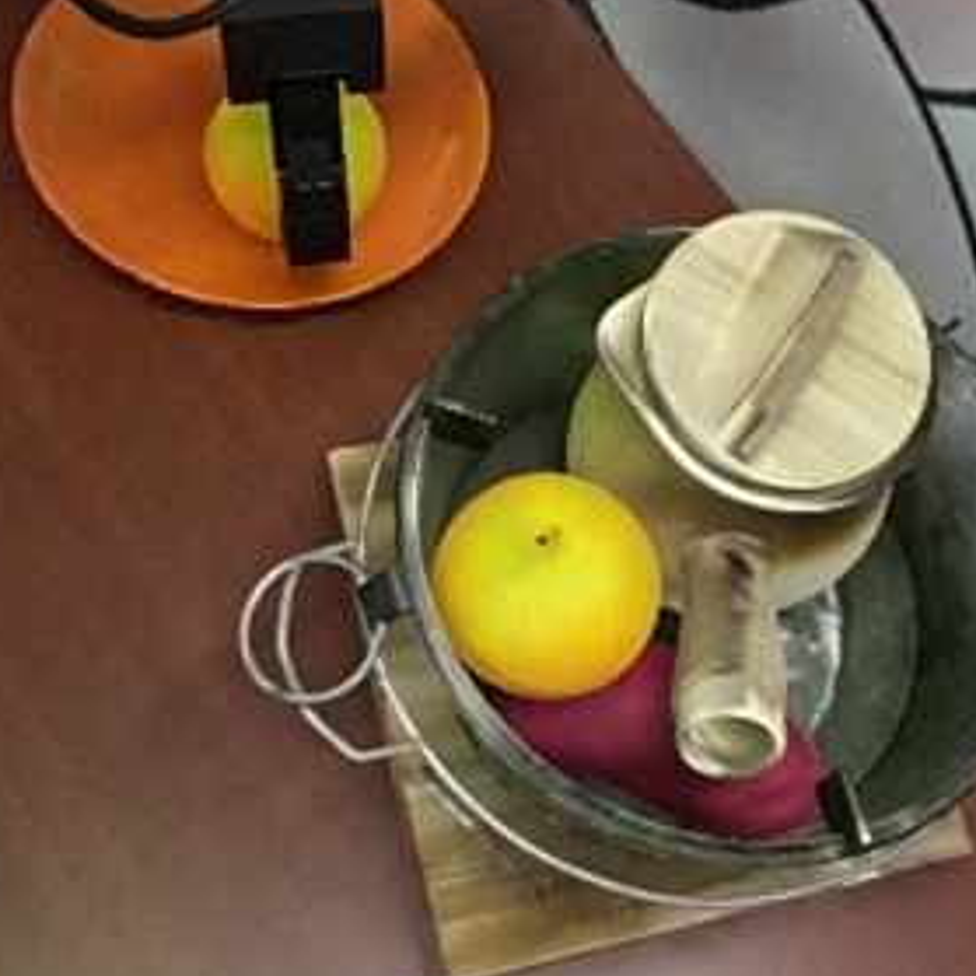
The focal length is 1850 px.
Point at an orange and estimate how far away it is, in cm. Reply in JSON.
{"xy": [575, 554], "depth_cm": 57.8}
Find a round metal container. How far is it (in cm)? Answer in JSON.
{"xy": [949, 683], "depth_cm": 66.6}
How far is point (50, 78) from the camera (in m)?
0.796
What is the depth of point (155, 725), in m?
0.699
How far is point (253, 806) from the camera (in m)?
0.694
